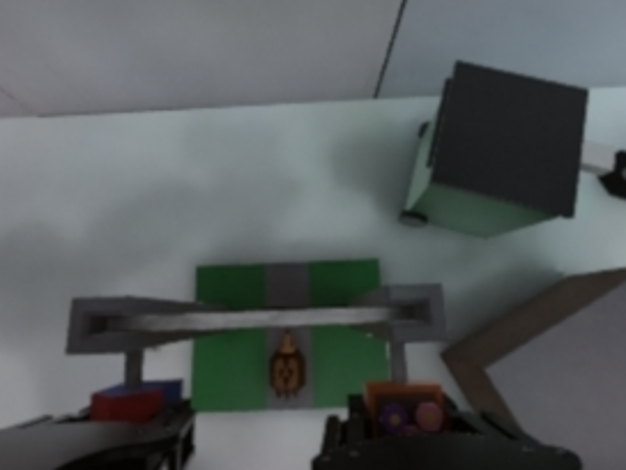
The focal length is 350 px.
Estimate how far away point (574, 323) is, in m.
0.233
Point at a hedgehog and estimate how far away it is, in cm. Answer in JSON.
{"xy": [279, 376], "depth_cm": 30.6}
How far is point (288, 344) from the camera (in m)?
0.325
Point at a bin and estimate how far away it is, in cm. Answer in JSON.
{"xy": [493, 120], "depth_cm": 27.2}
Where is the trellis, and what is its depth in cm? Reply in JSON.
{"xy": [281, 319], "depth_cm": 16.8}
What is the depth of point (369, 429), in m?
0.157
